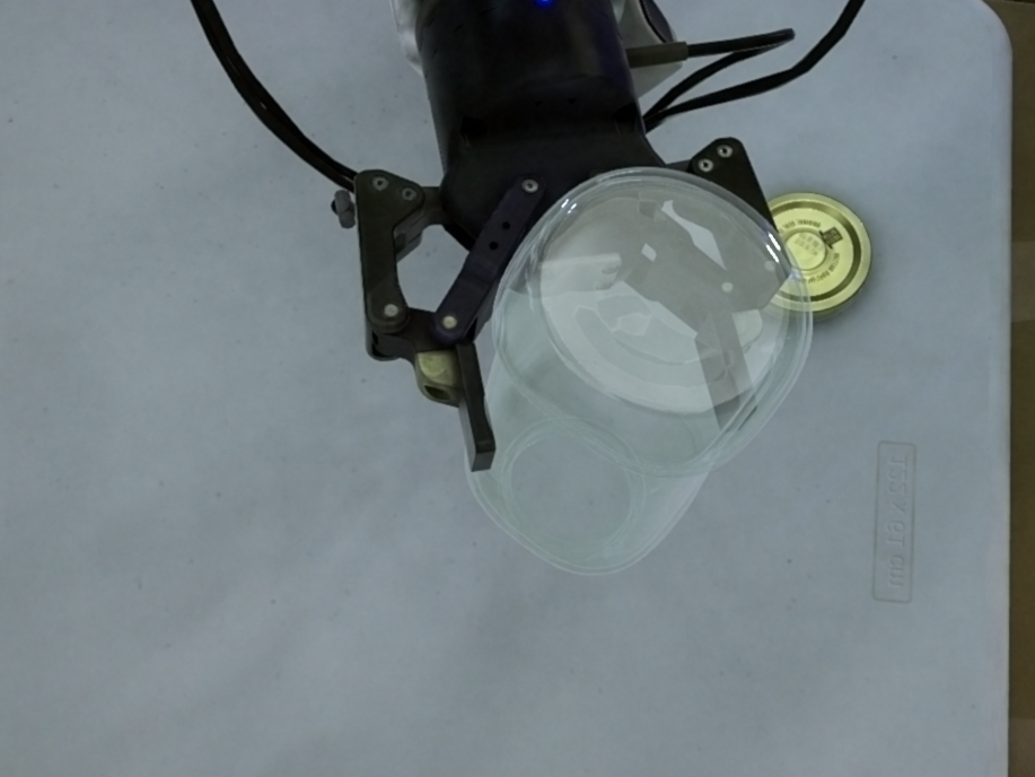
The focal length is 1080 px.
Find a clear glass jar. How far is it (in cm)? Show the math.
Pixel: (619, 360)
Edge pixels: (506, 268), (733, 457)
Size in pixels = sqrt((733 - 506)^2 + (457 - 268)^2) = 295 px
True size ≈ 7.8 cm
Depth = focal length * true size / size in pixels = 1080 * 7.8 / 295 = 28.6 cm
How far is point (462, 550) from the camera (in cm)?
51.0
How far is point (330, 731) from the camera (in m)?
0.49
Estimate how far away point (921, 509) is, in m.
0.51
